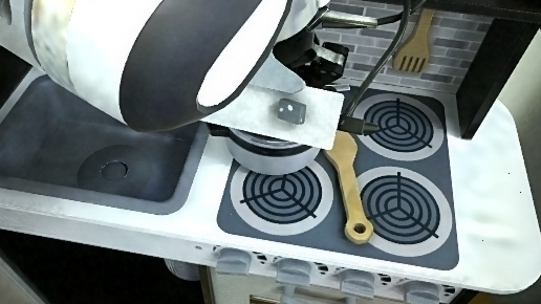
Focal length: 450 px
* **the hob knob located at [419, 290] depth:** 0.48 m
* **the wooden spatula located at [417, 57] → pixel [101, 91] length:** 0.48 m
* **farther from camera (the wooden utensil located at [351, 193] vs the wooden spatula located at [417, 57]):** the wooden spatula
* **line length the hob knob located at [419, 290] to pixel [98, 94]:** 0.42 m
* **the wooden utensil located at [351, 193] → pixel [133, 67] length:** 0.37 m
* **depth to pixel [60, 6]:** 0.17 m
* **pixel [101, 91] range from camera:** 0.18 m
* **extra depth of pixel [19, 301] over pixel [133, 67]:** 0.61 m
